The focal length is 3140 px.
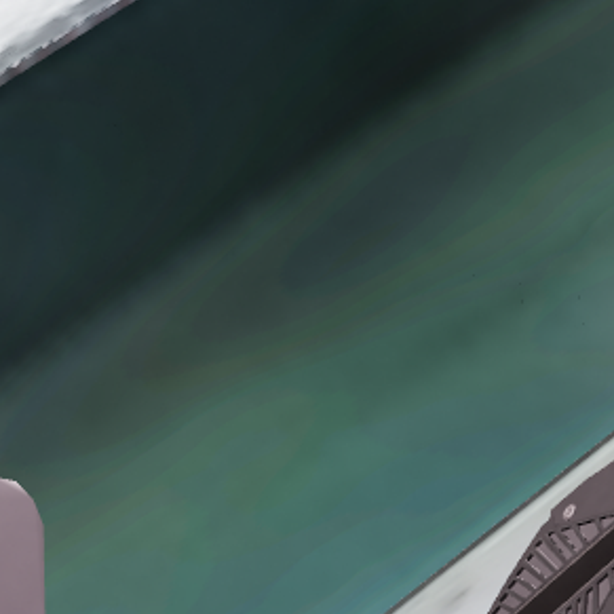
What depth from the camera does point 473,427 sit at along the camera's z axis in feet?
3.845

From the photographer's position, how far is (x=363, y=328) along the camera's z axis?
123.5cm

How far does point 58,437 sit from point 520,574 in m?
0.321

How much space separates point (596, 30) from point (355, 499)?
0.311 m

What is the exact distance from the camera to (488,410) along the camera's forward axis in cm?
117.8

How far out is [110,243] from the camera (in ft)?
4.319

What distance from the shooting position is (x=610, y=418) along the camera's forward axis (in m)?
1.160

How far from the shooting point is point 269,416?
120.2 centimetres

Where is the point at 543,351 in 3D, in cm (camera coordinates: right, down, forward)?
(9.0, 1.7, 120.0)

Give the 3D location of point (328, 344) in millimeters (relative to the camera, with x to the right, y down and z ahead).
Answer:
(8, 15, 1230)

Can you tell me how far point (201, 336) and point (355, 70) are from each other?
0.616 ft

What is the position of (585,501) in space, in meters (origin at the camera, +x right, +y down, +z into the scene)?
(0.083, 0.058, 0.933)

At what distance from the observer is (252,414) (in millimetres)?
1205

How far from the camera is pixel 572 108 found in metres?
1.328

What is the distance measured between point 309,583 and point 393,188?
0.241 meters

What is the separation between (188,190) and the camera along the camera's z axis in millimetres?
1336
